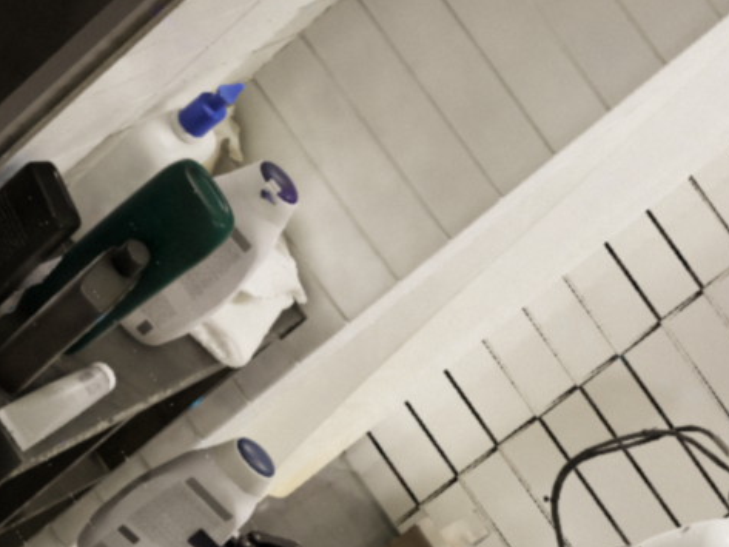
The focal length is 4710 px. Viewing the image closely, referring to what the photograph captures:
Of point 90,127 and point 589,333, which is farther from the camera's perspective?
point 589,333

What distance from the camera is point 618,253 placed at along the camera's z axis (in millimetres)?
5508

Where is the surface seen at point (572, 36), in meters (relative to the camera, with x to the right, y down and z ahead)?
(0.183, -0.209, 4.148)

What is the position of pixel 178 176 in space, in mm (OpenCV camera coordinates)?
(-159, -83, 4009)

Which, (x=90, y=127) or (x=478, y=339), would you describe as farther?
(x=478, y=339)

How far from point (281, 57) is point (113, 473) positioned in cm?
49.3

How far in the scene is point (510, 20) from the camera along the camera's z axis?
13.708 feet

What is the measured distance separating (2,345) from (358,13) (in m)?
0.47

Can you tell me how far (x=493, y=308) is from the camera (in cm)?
518.6

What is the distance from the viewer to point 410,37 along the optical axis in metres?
4.24

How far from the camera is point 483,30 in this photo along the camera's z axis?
419.7 centimetres

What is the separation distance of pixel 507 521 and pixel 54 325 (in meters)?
1.77

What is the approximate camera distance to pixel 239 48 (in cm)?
418.3

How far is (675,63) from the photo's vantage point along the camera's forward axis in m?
4.14

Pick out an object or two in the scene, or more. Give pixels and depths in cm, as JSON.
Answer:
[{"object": "black bottle", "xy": [13, 245], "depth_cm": 399.6}, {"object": "small white tube", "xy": [45, 410], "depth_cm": 406.2}, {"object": "dark brown bottle", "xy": [73, 302], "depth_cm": 398.5}]

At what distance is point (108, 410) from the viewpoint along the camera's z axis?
413.8 cm

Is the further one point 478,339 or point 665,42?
point 478,339

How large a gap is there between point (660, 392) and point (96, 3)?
1307 millimetres
